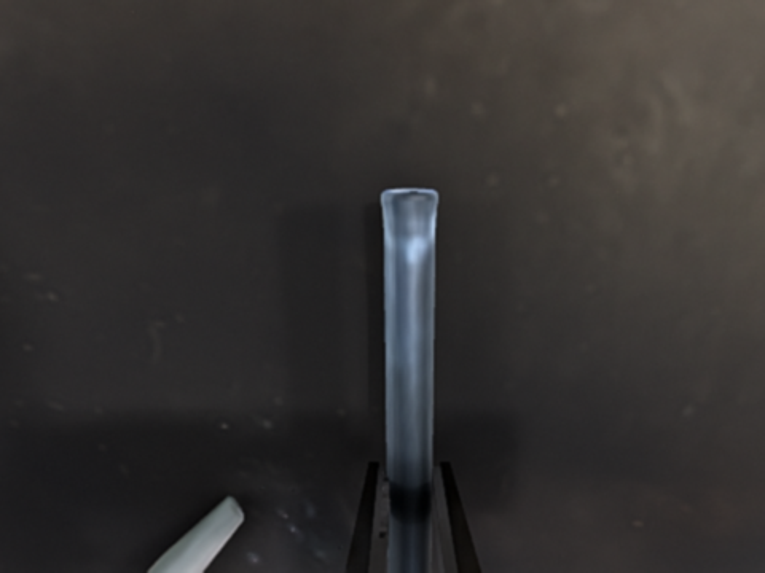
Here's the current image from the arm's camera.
finger-to-off-white hex bolt gap (cm)	10.2
